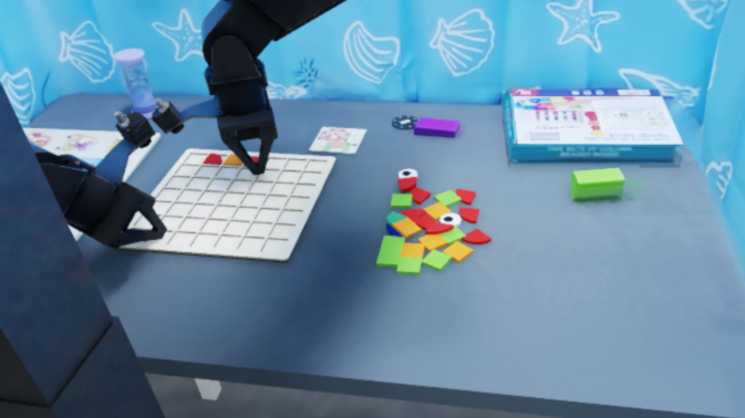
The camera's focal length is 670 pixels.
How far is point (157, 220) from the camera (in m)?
0.782
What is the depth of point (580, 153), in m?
0.884
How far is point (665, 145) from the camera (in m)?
0.876
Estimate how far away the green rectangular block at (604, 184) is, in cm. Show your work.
Real size ≈ 6.4 cm
Endpoints: (570, 187), (624, 183)
Apparent size = sqrt((624 - 570)^2 + (187 - 183)^2) = 54 px
Distance from the camera = focal length * real size / apparent size = 670 * 6.4 / 54 = 79.4 cm
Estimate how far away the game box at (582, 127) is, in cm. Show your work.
Real size ≈ 23.2 cm
Endpoints: (504, 127), (676, 127)
Apparent size = 676 - 504 = 172 px
Distance from the camera = focal length * real size / apparent size = 670 * 23.2 / 172 = 90.4 cm
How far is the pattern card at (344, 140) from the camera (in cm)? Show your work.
Real size ≈ 6.6 cm
Endpoints: (315, 139), (360, 141)
Apparent size = sqrt((360 - 315)^2 + (141 - 139)^2) = 45 px
Distance from the camera = focal length * real size / apparent size = 670 * 6.6 / 45 = 98.3 cm
